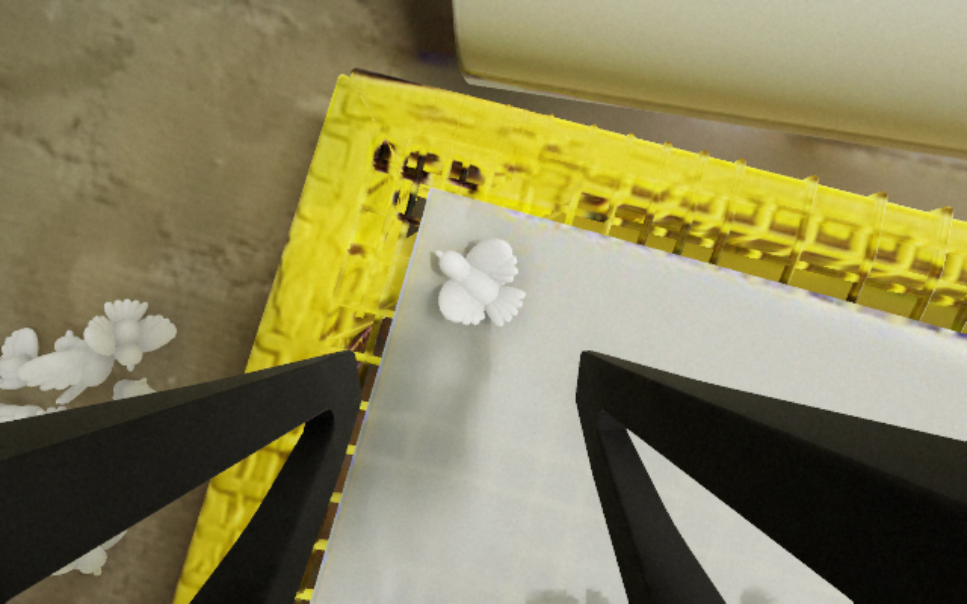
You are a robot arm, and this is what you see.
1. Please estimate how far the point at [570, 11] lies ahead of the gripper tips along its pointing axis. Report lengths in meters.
About 0.058 m along the axis.
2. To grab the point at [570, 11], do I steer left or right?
That's right.
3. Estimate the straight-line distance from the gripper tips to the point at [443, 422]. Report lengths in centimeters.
The fingertips are 4.5 cm from the point at [443, 422].
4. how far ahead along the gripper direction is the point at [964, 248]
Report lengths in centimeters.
4.2 cm from the fingertips.
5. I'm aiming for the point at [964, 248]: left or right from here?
It's right for the point at [964, 248].
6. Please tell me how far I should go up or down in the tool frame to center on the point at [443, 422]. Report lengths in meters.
The gripper's vertical error to the point at [443, 422], expressed in its own frame, is 0.036 m down.
